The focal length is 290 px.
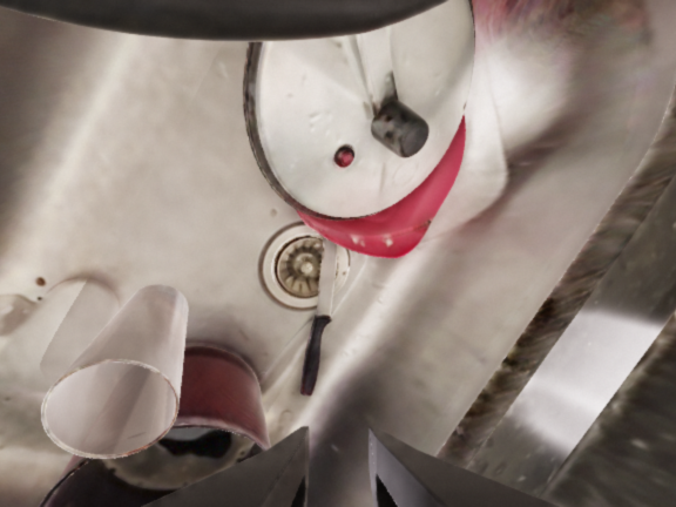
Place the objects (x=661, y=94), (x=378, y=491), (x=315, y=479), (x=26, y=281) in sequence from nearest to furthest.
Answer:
(x=378, y=491)
(x=661, y=94)
(x=26, y=281)
(x=315, y=479)

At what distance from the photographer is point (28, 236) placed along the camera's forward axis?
0.685 ft

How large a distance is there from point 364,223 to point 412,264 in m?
0.07

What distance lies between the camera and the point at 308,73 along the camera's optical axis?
17.5 cm

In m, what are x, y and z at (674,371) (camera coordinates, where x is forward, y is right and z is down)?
(0.209, 0.233, 0.082)

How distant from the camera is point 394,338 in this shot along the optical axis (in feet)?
0.97

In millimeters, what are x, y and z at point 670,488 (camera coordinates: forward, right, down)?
(187, 207, 147)

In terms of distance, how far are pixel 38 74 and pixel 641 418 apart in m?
0.43

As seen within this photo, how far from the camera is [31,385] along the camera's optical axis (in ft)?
0.81

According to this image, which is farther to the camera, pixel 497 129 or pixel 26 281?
pixel 497 129

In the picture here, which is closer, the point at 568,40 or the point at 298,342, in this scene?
the point at 568,40

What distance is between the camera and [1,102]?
14.4cm

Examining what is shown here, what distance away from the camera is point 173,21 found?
0.08 metres

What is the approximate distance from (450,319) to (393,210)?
121mm

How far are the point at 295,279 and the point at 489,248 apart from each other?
0.19 meters

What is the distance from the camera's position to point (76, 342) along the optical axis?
0.25m

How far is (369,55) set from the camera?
0.17 m
